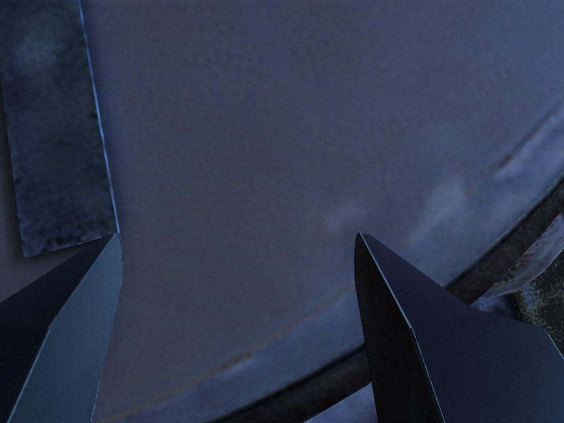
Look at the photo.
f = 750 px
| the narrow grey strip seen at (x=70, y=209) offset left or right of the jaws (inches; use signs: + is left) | 1.4 |
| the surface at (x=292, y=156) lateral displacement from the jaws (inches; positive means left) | -0.4 |
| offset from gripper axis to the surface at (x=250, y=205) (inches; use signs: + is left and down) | [-0.1, 0.6] |
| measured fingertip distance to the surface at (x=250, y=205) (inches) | 2.0 |
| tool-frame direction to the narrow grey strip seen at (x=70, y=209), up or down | down |
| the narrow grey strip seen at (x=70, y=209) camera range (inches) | 5.9 |
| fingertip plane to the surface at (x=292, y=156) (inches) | 2.1 |
